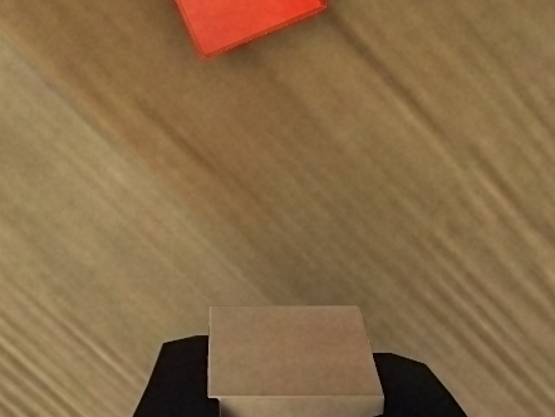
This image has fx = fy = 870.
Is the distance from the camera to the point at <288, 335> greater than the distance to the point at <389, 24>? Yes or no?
no
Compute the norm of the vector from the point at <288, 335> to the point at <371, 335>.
approximately 9.3 centimetres
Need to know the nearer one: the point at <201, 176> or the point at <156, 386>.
the point at <156, 386>
